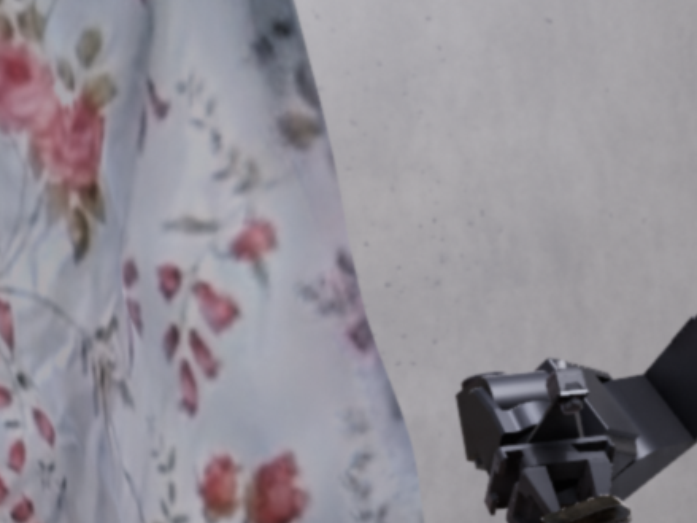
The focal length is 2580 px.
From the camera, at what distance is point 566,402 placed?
2.059m

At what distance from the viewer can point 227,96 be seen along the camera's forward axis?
1.148 meters

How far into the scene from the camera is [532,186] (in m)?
3.093

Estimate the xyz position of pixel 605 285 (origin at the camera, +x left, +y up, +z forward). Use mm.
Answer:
(-314, -29, 3146)

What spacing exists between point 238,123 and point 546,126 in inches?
78.10

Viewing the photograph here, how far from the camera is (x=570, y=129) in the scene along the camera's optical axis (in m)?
3.123

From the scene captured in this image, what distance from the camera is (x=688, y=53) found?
3219mm

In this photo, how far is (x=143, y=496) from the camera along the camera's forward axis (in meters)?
1.188

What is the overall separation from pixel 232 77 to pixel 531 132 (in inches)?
77.45

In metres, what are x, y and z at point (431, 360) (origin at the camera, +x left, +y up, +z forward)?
(-0.096, -0.115, 3.013)

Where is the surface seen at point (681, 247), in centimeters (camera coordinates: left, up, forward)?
(-41.5, 1.8, 320.8)

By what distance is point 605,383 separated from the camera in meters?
2.444

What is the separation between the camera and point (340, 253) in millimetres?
1105

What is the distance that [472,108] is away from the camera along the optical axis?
10.007 feet
